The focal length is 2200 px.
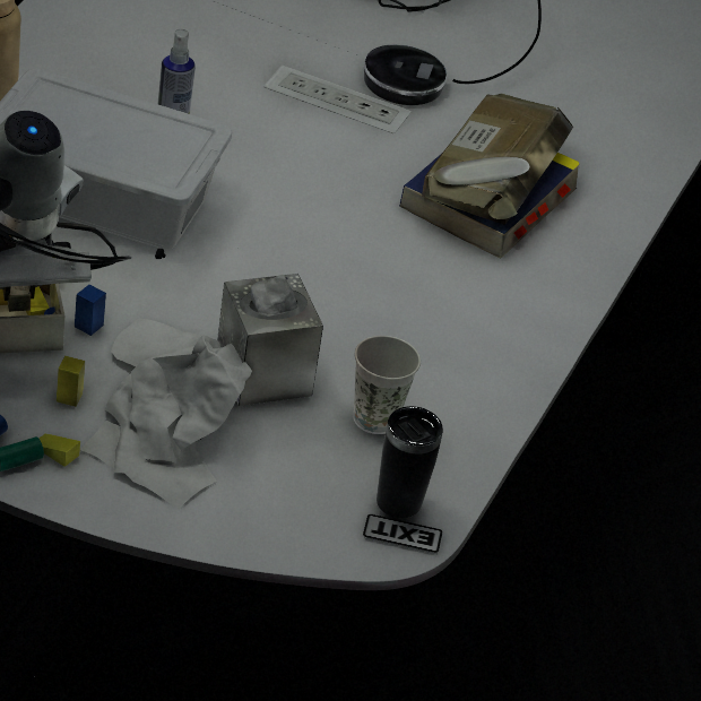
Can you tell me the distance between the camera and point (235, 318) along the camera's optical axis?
294.6cm

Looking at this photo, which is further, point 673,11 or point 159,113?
point 673,11

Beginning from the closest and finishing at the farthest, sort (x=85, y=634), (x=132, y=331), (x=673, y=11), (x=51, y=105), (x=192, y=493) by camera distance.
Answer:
(x=192, y=493) < (x=132, y=331) < (x=51, y=105) < (x=85, y=634) < (x=673, y=11)

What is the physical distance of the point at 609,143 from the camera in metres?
3.57

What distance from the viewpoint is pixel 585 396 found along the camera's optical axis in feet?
13.64

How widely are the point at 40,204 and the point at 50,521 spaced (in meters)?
0.40

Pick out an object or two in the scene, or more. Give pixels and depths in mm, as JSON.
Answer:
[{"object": "black tumbler", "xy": [400, 491], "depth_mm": 2823}, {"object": "black round speakerphone", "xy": [391, 83], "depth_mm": 3571}]

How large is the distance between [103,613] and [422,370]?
0.82m

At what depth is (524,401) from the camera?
3.07m

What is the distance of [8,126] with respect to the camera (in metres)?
2.72

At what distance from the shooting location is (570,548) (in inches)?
151.45

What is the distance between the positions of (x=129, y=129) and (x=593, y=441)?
1241 millimetres

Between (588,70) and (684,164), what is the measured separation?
0.28 meters

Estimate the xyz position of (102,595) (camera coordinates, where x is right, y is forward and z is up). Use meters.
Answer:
(-0.409, 3.626, -0.404)

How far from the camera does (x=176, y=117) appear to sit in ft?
10.71

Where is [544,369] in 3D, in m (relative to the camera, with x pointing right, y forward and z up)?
(0.276, 3.128, -0.027)

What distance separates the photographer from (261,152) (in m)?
3.43

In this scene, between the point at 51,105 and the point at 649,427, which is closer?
the point at 51,105
